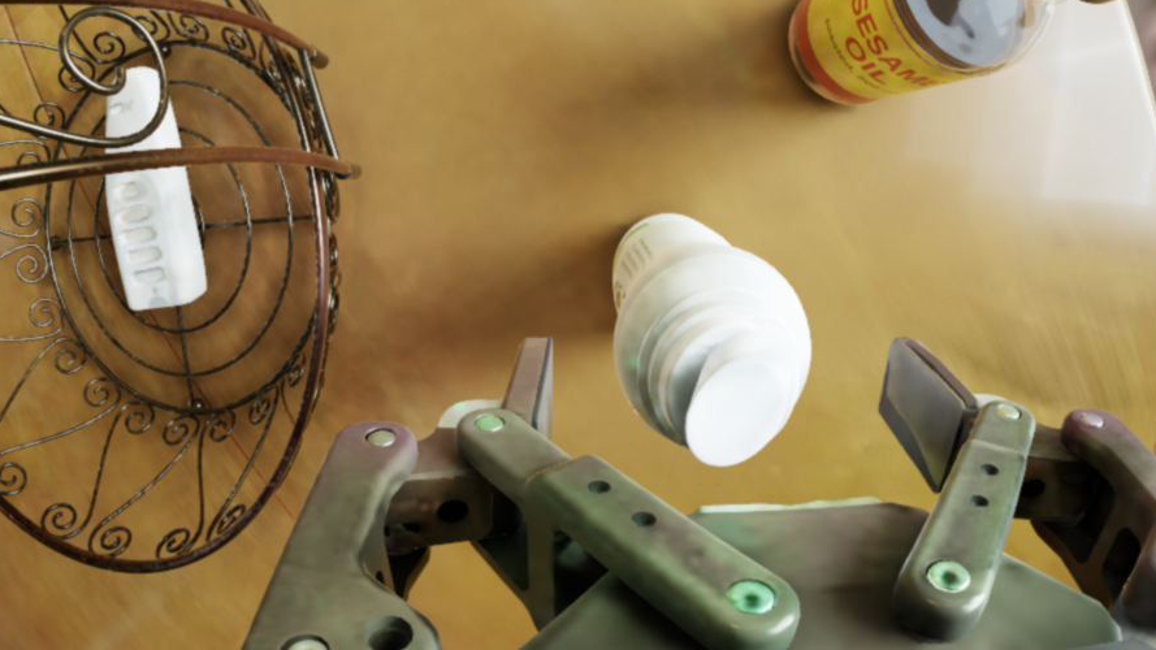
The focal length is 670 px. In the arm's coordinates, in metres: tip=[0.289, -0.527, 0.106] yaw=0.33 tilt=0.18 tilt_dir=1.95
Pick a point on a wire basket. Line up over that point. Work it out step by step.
Wire basket: at (325, 312)
Spot straight below the gripper: (667, 268)
Gap right in the picture ≈ -0.124 m
Gap up in the picture ≈ -0.002 m
Picture right, in the arm's axes = (cos(yaw), sin(yaw)) = (cos(0.33), sin(0.33)) = (0.946, 0.324)
Picture up, in the arm's axes = (-sin(yaw), cos(yaw)) = (-0.324, 0.946)
Move = gap right × picture right + gap up × picture up = -0.124 × (0.946, 0.324) + (-0.002) × (-0.324, 0.946) = (-0.117, -0.042) m
New position = tip + move = (0.289, -0.527) + (-0.117, -0.042) = (0.172, -0.569) m
Length of the move = √((-0.117)² + (-0.042)²) = 0.124 m
Lined up before the move (within 0.02 m)? 0.124 ≥ 0.02, so no
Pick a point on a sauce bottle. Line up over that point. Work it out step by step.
Sauce bottle: at (940, 12)
Spot straight below the gripper: (667, 268)
Gap right in the picture ≈ 0.071 m
Gap up in the picture ≈ 0.099 m
Picture right, in the arm's axes = (cos(yaw), sin(yaw)) = (cos(0.33), sin(0.33)) = (0.946, 0.324)
Picture up, in the arm's axes = (-sin(yaw), cos(yaw)) = (-0.324, 0.946)
Move = gap right × picture right + gap up × picture up = 0.071 × (0.946, 0.324) + 0.099 × (-0.324, 0.946) = (0.035, 0.117) m
New position = tip + move = (0.289, -0.527) + (0.035, 0.117) = (0.324, -0.410) m
Length of the move = √(0.035² + 0.117²) = 0.122 m
Lined up before the move (within 0.02 m)? 0.122 ≥ 0.02, so no
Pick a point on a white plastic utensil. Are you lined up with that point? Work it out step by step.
White plastic utensil: at (161, 221)
Spot straight below the gripper: (667, 268)
Gap right in the picture ≈ -0.256 m
Gap up in the picture ≈ 0.023 m
Picture right, in the arm's axes = (cos(yaw), sin(yaw)) = (cos(0.33), sin(0.33)) = (0.946, 0.324)
Picture up, in the arm's axes = (-sin(yaw), cos(yaw)) = (-0.324, 0.946)
Move = gap right × picture right + gap up × picture up = -0.256 × (0.946, 0.324) + 0.023 × (-0.324, 0.946) = (-0.250, -0.061) m
New position = tip + move = (0.289, -0.527) + (-0.250, -0.061) = (0.039, -0.588) m
Length of the move = √((-0.250)² + (-0.061)²) = 0.257 m
Lined up (within 0.02 m)? 0.257 ≥ 0.02, so no
